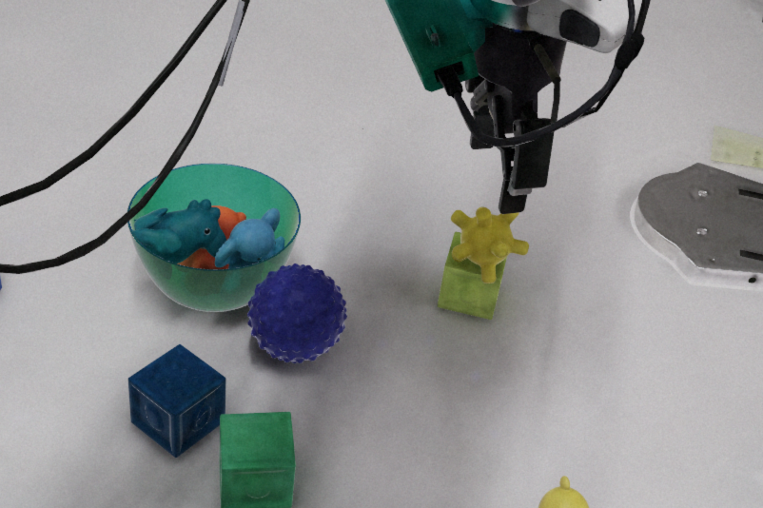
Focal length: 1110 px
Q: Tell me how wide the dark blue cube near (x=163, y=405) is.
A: 3.2 in or so.
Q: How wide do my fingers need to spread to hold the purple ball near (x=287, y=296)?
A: 3.2 in
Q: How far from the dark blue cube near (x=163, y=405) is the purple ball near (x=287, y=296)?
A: Best guess: 5.5 in.
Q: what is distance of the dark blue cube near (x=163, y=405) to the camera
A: The camera is 33.9 in from the dark blue cube near (x=163, y=405).
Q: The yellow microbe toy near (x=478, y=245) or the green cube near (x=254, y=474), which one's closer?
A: The green cube.
